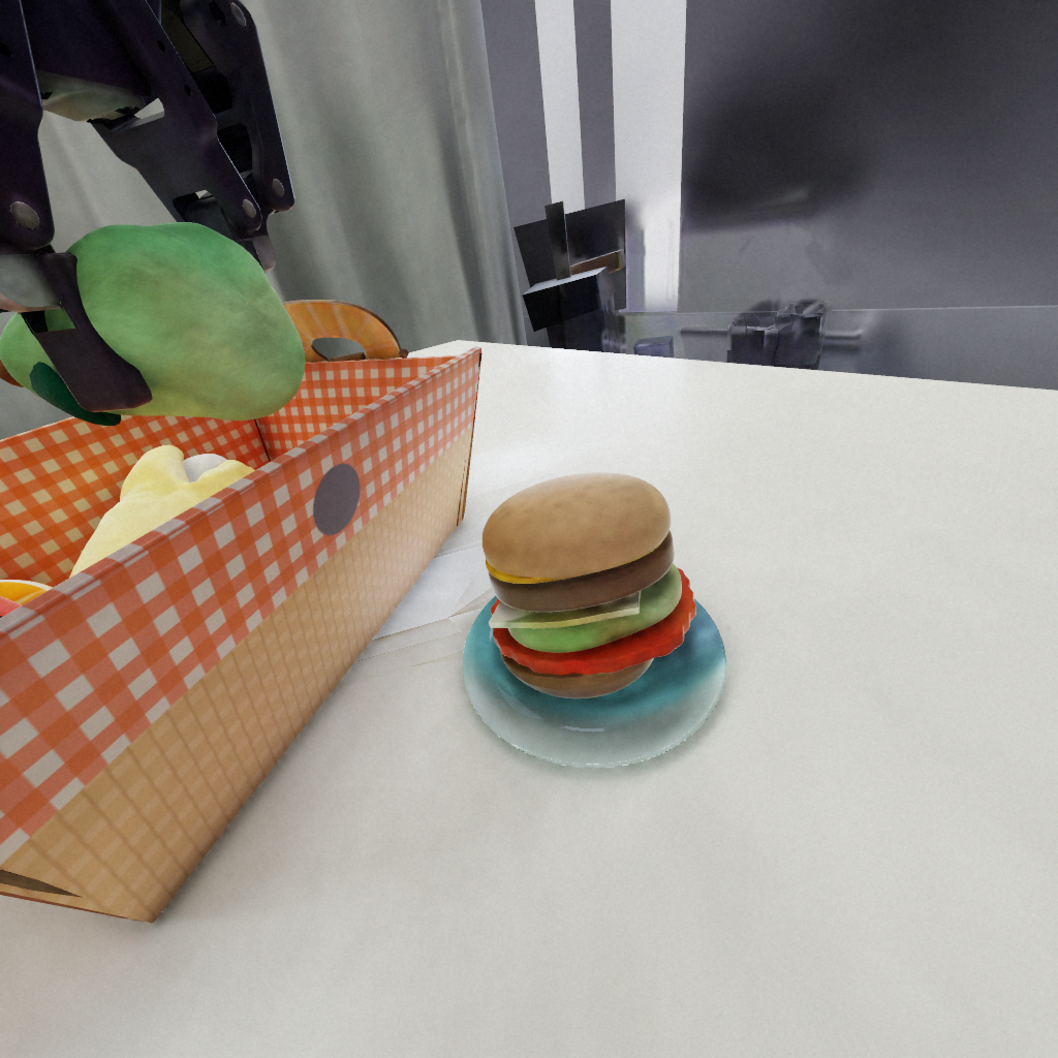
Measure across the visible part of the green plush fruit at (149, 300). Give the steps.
Real span ≈ 5.4 cm
Opposite edges: (146, 226), (154, 416)
Span in the image = sqrt((154 - 146)^2 + (416 - 226)^2) = 190 px
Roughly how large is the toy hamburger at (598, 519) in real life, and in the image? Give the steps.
Real span ≈ 6.4 cm
Opposite edges: (482, 543), (668, 506)
Span in the image = sqrt((668 - 482)^2 + (543 - 506)^2) = 190 px
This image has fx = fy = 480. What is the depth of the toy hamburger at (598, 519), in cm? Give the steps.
Distance = focal length * real span / span in the image = 480 * 6.4 / 190 = 16.2 cm
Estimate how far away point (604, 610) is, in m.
0.16
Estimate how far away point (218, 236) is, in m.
0.15
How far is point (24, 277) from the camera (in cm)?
11.1
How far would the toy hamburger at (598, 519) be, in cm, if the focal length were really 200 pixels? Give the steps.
Distance = focal length * real span / span in the image = 200 * 6.4 / 190 = 6.7 cm
